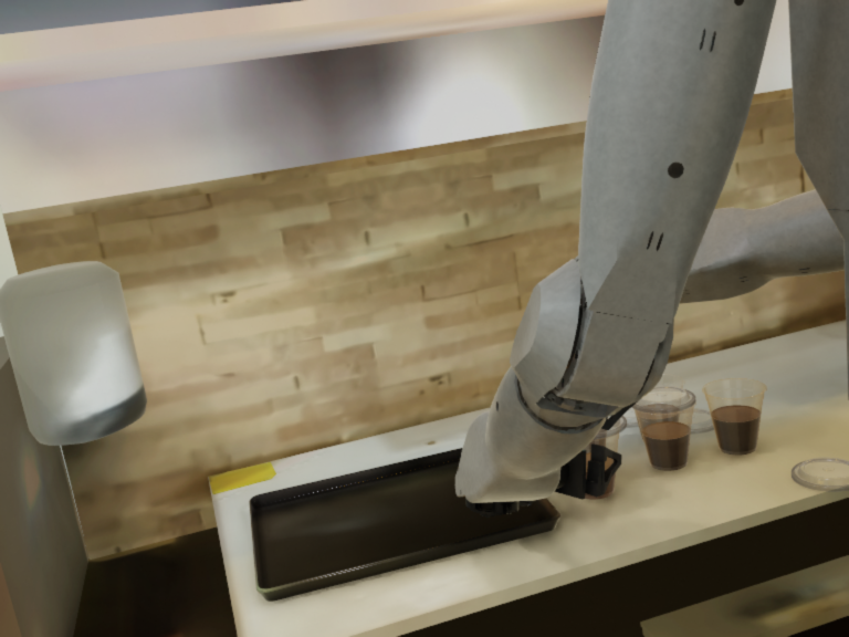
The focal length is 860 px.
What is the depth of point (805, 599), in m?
1.112
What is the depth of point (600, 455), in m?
1.137
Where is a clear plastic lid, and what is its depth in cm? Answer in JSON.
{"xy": [832, 482], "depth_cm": 113.9}
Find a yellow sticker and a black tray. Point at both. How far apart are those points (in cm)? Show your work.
Yellow sticker: pixel (249, 477), depth ~ 147.3 cm
Black tray: pixel (304, 546), depth ~ 119.2 cm
Offset in the image plane ~ 14.2 cm
Depth offset = 147.3 - 119.2 = 28.1 cm
Straight-line distance = sqrt(offset in the image plane**2 + depth offset**2) = sqrt(14.2**2 + 28.1**2) = 31.5 cm
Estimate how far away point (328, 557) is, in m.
1.151
